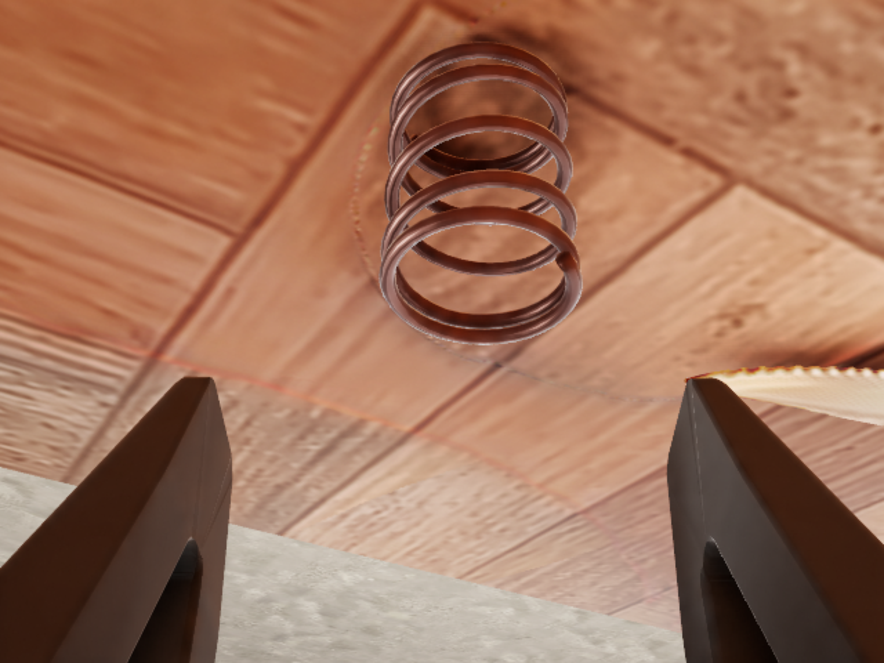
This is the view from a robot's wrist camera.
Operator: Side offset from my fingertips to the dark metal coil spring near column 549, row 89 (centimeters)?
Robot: Right by 1.1 cm.
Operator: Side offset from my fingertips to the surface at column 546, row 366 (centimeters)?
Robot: Right by 1.7 cm.
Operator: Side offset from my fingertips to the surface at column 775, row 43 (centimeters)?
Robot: Right by 3.8 cm.
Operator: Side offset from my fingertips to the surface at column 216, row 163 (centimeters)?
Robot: Left by 3.1 cm.
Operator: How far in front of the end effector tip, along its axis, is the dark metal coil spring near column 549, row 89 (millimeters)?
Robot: Approximately 36 mm.
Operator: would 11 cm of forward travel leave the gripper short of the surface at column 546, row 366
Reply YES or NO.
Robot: NO.
